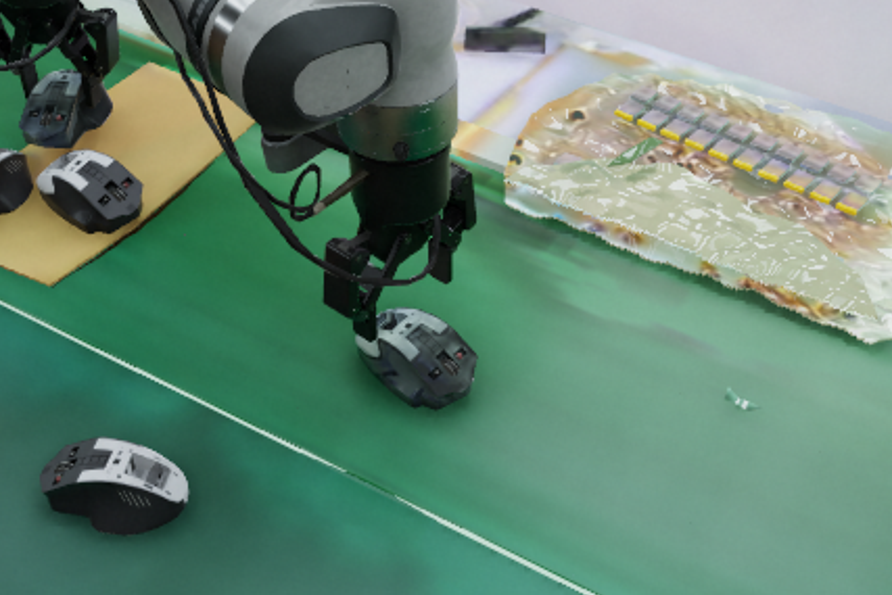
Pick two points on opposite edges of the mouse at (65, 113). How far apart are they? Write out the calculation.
Physical size ≈ 7.0 cm
Opposite edges: (29, 95), (95, 128)
Apparent size = √((95 − 29)² + (128 − 95)²) = 74 px
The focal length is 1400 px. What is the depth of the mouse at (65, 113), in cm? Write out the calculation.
Distance from the camera = focal length × physical size ÷ apparent size = 1400 × 7.0 ÷ 74 = 132.4 cm
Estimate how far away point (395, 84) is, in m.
0.944
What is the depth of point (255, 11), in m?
0.870
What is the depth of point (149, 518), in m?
1.087
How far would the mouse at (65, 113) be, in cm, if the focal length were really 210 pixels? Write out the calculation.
Distance from the camera = focal length × physical size ÷ apparent size = 210 × 7.0 ÷ 74 = 19.9 cm
